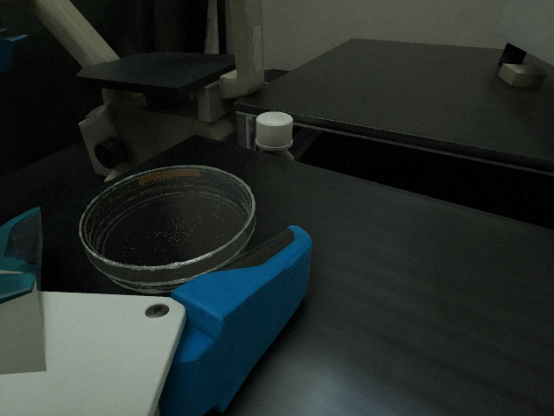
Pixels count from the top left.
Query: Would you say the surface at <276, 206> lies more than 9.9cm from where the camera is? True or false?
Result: true
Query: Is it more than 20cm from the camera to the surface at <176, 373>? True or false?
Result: false
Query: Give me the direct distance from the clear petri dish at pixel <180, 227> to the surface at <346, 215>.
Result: Roughly 11.2cm.
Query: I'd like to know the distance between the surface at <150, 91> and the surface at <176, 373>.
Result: Close to 33.0cm.
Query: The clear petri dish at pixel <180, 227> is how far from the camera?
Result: 17.4cm or so.
